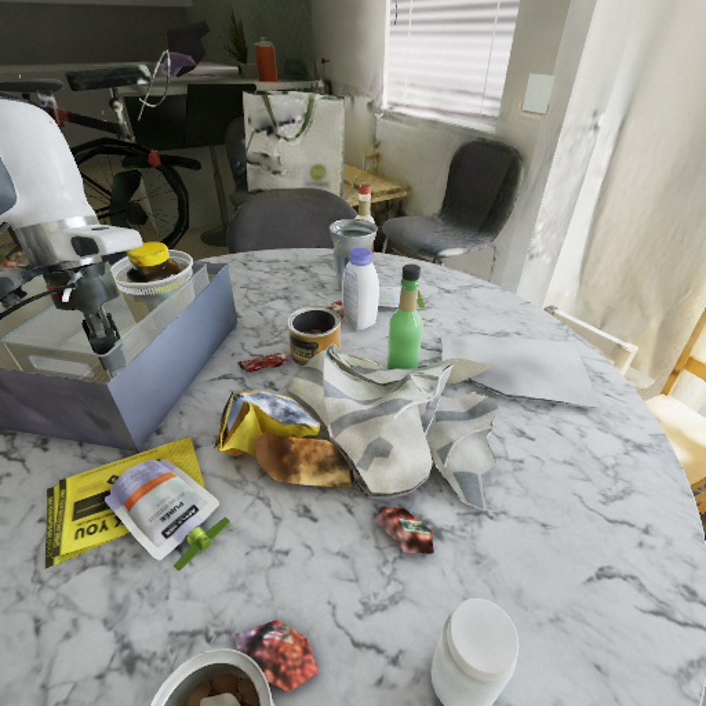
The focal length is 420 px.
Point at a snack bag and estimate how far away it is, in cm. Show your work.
Location: (268, 440)
Opposite edges: (223, 408), (350, 473)
Span in pixels = sqrt((350 - 223)^2 + (473 - 408)^2) = 143 px
Actual span: about 16.3 cm
Distance = focal length * actual span / span in pixels = 420 * 16.3 / 143 = 47.9 cm
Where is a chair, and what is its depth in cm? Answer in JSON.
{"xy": [476, 208], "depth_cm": 188.6}
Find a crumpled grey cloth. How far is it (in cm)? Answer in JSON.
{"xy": [348, 406], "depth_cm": 50.9}
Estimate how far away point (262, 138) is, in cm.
200.1
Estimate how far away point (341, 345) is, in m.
0.712
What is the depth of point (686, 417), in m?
1.216
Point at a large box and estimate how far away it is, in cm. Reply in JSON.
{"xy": [170, 359], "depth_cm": 56.6}
